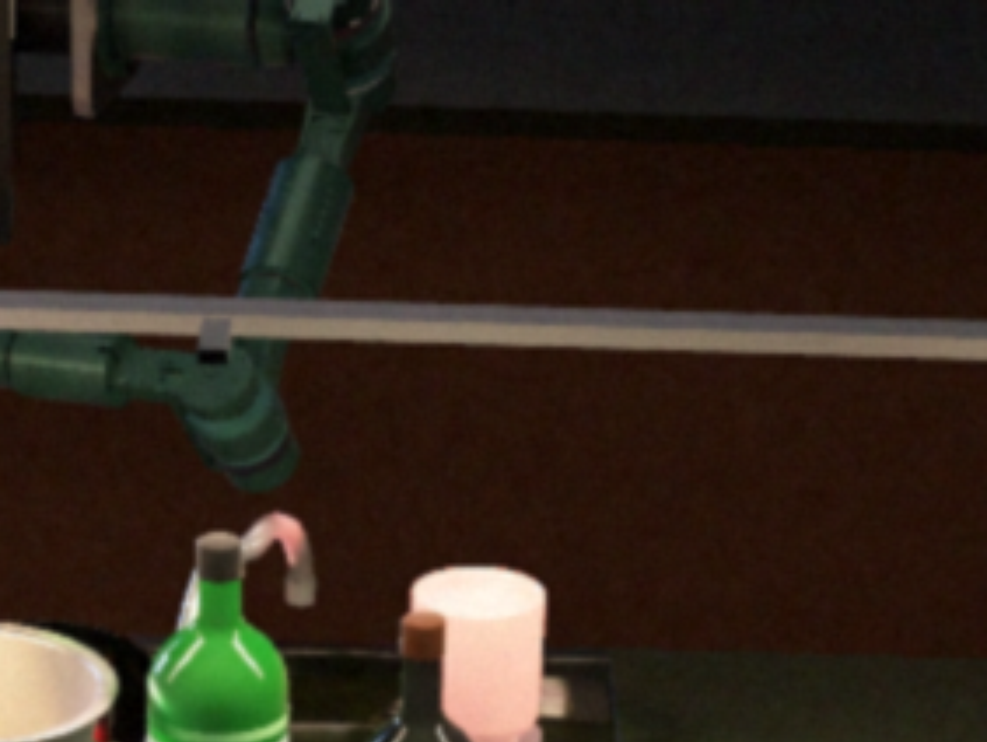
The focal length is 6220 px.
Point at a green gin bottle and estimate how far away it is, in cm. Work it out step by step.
Location: (218, 652)
Edge pixels: (147, 733), (287, 733)
Size in the image = 287 - 147 = 140 px
True size ~ 9.8 cm
Depth = focal length * true size / size in the image = 6220 * 9.8 / 140 = 435.4 cm
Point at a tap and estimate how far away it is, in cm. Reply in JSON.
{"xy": [253, 533], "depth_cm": 457.0}
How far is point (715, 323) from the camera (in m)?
4.29
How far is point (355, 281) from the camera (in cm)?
611.6
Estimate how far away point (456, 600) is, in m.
4.53
